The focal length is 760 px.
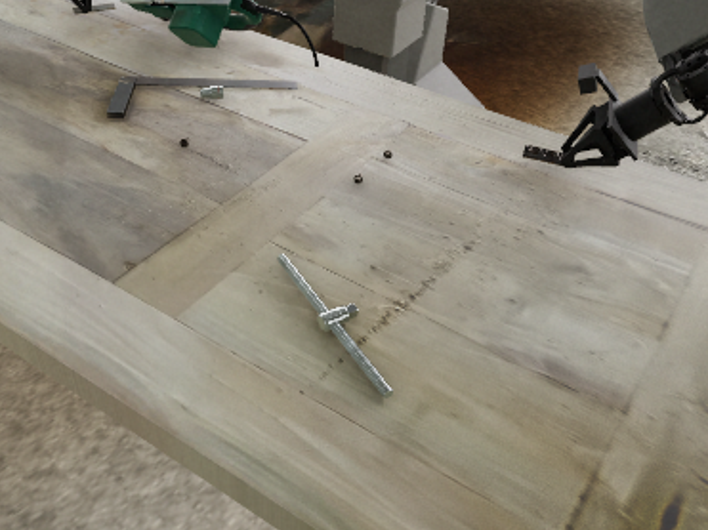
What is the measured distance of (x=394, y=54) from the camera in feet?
5.73

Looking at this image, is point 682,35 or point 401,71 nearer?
point 682,35

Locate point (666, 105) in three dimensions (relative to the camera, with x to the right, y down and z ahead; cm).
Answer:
(42.0, -21.4, 104.1)

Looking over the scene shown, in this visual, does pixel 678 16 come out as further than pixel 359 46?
No

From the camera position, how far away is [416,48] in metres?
1.98

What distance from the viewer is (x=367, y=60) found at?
1.80 meters

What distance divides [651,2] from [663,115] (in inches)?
6.25

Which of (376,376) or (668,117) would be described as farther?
(668,117)

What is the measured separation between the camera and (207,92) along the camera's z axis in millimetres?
1272

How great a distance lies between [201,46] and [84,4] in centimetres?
29.2

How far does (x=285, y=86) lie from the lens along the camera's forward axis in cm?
132.7

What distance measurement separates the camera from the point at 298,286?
925 millimetres

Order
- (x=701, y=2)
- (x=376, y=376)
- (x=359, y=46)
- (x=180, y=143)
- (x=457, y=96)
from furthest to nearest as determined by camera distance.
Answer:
(x=457, y=96) > (x=359, y=46) > (x=180, y=143) > (x=701, y=2) > (x=376, y=376)

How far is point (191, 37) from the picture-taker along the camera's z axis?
4.499ft

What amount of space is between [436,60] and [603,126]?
1070 mm

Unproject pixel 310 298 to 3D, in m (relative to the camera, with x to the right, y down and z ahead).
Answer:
(-0.053, 0.040, 0.907)

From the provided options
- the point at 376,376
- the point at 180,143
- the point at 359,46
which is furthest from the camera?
the point at 359,46

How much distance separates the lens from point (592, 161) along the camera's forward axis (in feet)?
3.68

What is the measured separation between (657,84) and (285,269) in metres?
0.56

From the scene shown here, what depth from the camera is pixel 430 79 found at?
6.738ft

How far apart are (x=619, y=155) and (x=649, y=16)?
19.3cm

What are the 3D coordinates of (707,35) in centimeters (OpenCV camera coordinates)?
(46.0, -30.0, 101.1)

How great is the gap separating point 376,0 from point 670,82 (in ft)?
2.66
